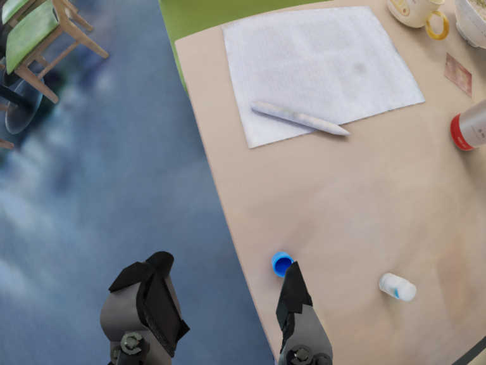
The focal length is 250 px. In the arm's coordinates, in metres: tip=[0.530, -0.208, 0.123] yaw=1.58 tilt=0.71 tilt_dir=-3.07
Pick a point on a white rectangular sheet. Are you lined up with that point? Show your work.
White rectangular sheet: pixel (319, 64)
Where the gripper would land, going straight down: (245, 239)
Gap right in the image ~ 0.110 m
Gap up in the image ~ 0.246 m
Image right, in the arm's axes = (cos(yaw), sin(yaw)) = (cos(1.58), sin(1.58)) = (-0.009, 1.000)
Image up, in the arm's axes = (-sin(yaw), cos(yaw)) = (-1.000, -0.009)
Move = gap right * image right + gap up * image up = 0.110 * (-0.009, 1.000) + 0.246 * (-1.000, -0.009) = (-0.247, 0.108) m
New position = tip + move = (0.530, -0.208) + (-0.247, 0.108) = (0.283, -0.100) m
Distance to move = sqrt((-0.247)**2 + 0.108**2) = 0.270 m
Lined up (within 0.02 m)? 0.270 >= 0.02, so no
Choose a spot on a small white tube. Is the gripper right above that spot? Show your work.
Small white tube: pixel (403, 291)
Where the gripper would land, going straight down: (245, 239)
Gap right in the image ~ 0.184 m
Gap up in the image ~ -0.066 m
Image right, in the arm's axes = (cos(yaw), sin(yaw)) = (cos(1.58), sin(1.58)) = (-0.009, 1.000)
Image up, in the arm's axes = (-sin(yaw), cos(yaw)) = (-1.000, -0.009)
Move = gap right * image right + gap up * image up = 0.184 * (-0.009, 1.000) + (-0.066) * (-1.000, -0.009) = (0.064, 0.185) m
New position = tip + move = (0.530, -0.208) + (0.064, 0.185) = (0.594, -0.023) m
Distance to move = sqrt(0.064**2 + 0.185**2) = 0.196 m
Lined up (within 0.02 m)? 0.196 >= 0.02, so no
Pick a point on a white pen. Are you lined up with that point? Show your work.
White pen: pixel (340, 130)
Where the gripper would land, going straight down: (245, 239)
Gap right in the image ~ 0.124 m
Gap up in the image ~ 0.136 m
Image right, in the arm's axes = (cos(yaw), sin(yaw)) = (cos(1.58), sin(1.58)) = (-0.009, 1.000)
Image up, in the arm's axes = (-sin(yaw), cos(yaw)) = (-1.000, -0.009)
Move = gap right * image right + gap up * image up = 0.124 * (-0.009, 1.000) + 0.136 * (-1.000, -0.009) = (-0.137, 0.123) m
New position = tip + move = (0.530, -0.208) + (-0.137, 0.123) = (0.393, -0.085) m
Distance to move = sqrt((-0.137)**2 + 0.123**2) = 0.184 m
Lined up (within 0.02 m)? 0.184 >= 0.02, so no
